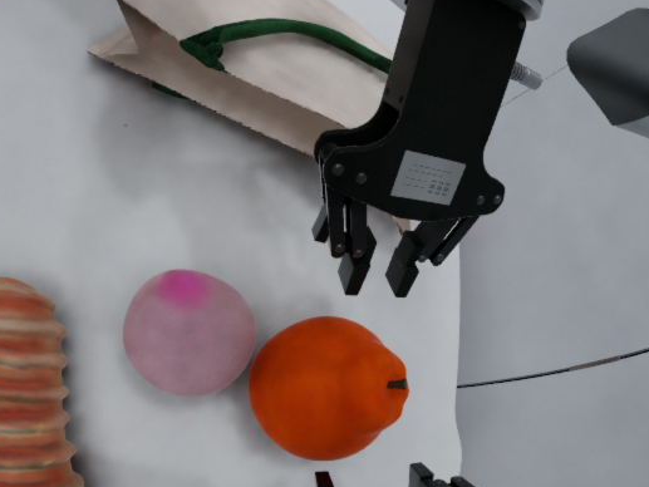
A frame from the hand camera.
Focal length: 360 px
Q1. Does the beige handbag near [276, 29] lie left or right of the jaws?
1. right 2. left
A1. 2

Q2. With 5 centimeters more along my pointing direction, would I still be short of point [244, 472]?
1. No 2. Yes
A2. 1

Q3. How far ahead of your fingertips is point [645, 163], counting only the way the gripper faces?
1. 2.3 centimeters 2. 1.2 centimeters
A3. 2

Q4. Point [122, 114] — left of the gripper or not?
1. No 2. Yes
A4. 2

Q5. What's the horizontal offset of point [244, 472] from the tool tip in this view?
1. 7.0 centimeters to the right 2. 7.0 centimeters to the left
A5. 2

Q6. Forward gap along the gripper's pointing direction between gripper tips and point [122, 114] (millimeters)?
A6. 18 millimeters

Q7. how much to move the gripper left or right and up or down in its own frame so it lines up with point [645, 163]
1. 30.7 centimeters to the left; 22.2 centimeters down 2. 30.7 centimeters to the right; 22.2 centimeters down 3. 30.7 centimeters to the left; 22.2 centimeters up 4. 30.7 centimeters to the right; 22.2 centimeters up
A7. 4

